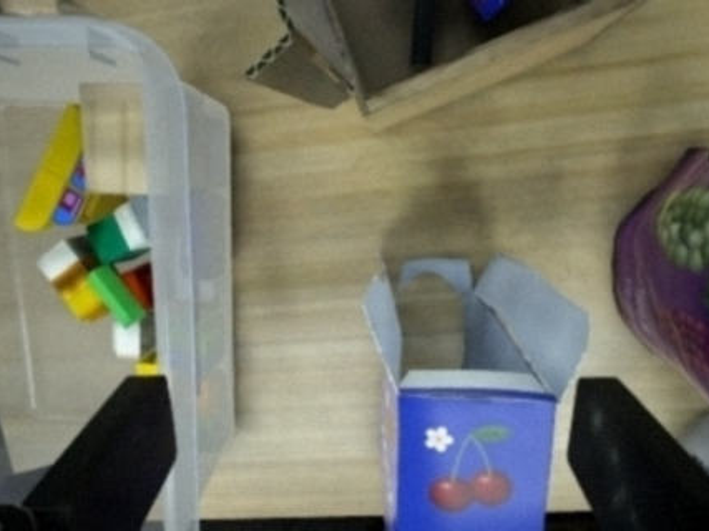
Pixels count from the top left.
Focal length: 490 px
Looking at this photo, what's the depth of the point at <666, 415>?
~38.3 cm
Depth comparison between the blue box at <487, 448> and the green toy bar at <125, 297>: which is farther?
the green toy bar
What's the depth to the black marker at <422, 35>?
~32.5 cm
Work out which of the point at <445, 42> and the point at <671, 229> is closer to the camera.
the point at <671, 229>
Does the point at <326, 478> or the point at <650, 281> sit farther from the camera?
the point at <326, 478>
